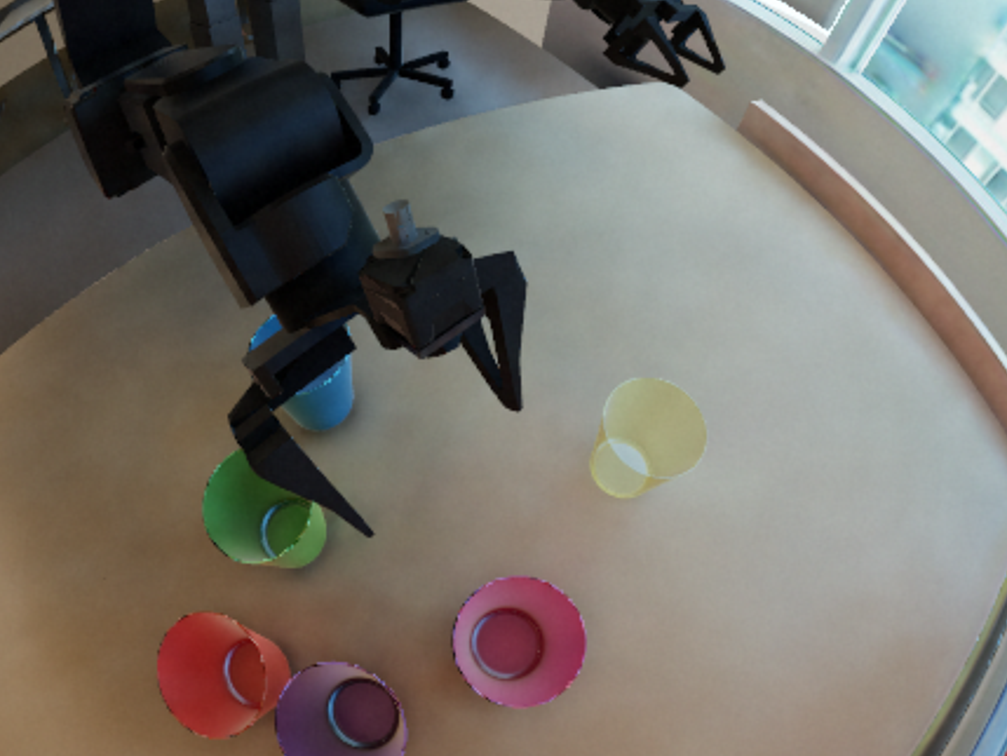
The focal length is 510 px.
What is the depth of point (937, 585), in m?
0.44
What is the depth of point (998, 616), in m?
0.45
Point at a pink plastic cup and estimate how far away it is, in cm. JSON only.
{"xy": [498, 649], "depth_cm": 35.3}
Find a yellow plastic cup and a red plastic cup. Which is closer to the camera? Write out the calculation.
Yellow plastic cup: pixel (630, 456), depth ≈ 43.3 cm
Red plastic cup: pixel (228, 665), depth ≈ 30.6 cm
Comparison: 30.6 < 43.3
Answer: red plastic cup
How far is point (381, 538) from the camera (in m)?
0.37
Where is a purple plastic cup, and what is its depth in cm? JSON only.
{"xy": [332, 729], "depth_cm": 30.4}
